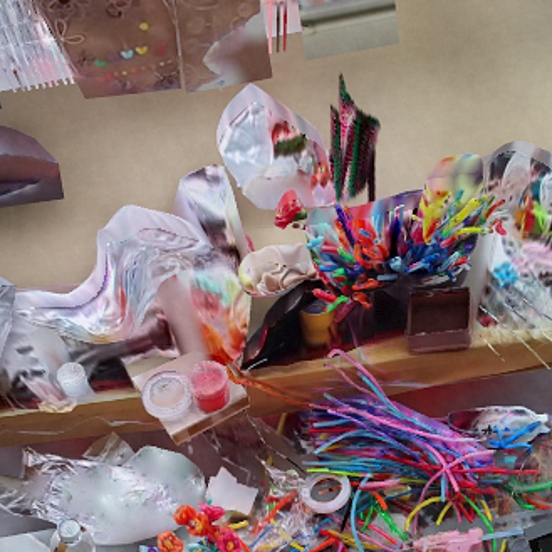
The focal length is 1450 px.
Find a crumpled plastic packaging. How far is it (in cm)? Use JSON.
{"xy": [96, 500], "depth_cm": 225.3}
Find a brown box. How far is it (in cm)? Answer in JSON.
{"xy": [447, 307], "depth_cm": 231.0}
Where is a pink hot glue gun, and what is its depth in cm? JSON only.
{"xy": [432, 547], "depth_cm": 219.1}
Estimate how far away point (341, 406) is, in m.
2.288
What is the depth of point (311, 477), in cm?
229.4
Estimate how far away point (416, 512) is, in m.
2.245
